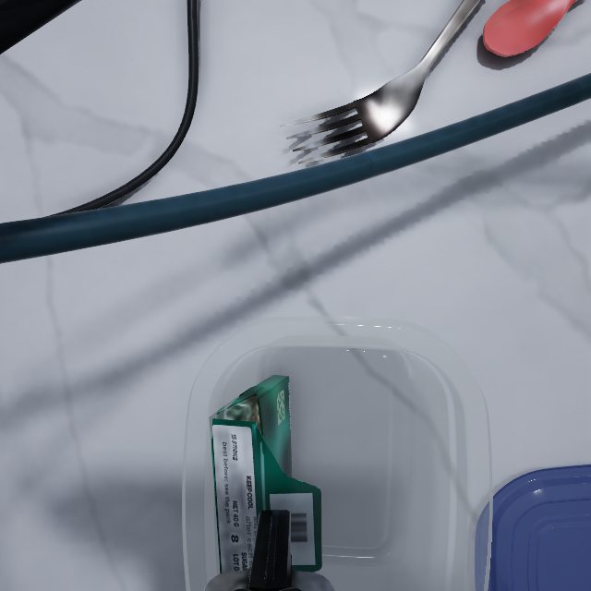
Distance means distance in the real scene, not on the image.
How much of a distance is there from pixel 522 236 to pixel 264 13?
16.9 centimetres

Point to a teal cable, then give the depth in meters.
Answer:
(86, 230), 0.098 meters

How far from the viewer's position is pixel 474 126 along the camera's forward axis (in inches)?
5.79

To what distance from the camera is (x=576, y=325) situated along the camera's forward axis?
0.685 ft

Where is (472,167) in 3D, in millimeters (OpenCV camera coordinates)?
(86, -62, 208)

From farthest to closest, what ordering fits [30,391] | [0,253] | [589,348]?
[30,391] > [589,348] > [0,253]

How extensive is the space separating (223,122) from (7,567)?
0.937ft

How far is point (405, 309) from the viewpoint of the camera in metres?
0.217

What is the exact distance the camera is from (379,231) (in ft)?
0.704

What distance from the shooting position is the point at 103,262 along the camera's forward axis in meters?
0.231

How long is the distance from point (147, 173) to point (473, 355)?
0.191 metres

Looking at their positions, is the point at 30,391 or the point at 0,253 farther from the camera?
the point at 30,391

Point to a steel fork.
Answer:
[392, 105]

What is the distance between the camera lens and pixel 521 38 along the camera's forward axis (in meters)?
0.197

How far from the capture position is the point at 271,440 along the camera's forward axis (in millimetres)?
196

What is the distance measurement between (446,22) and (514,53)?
3.6cm

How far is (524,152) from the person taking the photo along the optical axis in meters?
0.205

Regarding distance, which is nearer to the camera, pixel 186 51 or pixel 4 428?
pixel 186 51

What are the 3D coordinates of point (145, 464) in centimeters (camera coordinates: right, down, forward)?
(-8.4, 9.5, 23.8)
